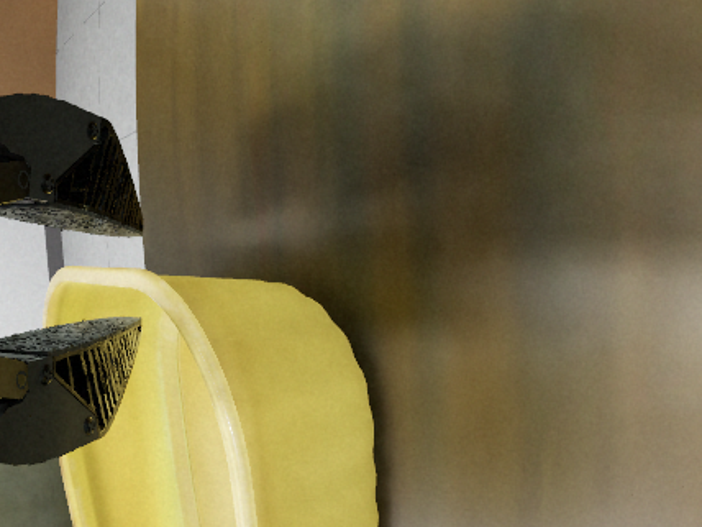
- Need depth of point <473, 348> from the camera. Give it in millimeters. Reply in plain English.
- The distance from the camera to point <473, 348> is 166 mm.
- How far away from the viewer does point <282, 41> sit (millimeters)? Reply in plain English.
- Looking through the camera, point <282, 41> is about 214 mm away.
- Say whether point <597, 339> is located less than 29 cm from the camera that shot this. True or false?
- true
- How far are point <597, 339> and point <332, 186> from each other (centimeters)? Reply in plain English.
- Point <597, 339> and point <332, 186> sit about 10.1 cm from each other.
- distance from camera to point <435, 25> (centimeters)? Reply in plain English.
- From where the picture was taken, point <435, 25> is about 16.5 cm away.
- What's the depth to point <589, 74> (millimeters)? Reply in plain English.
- The range from the camera to point <589, 74> is 134 mm.
